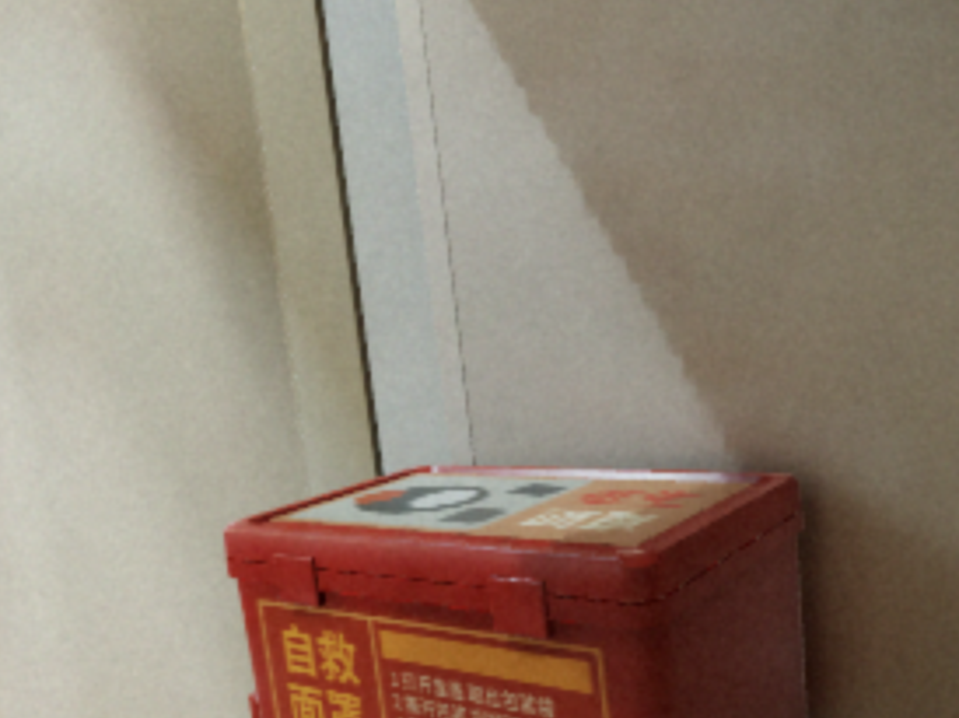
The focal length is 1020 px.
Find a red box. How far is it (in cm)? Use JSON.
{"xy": [617, 632], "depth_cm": 29.9}
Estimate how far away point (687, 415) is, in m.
0.419
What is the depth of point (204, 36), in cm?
71.6
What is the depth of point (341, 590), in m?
0.363
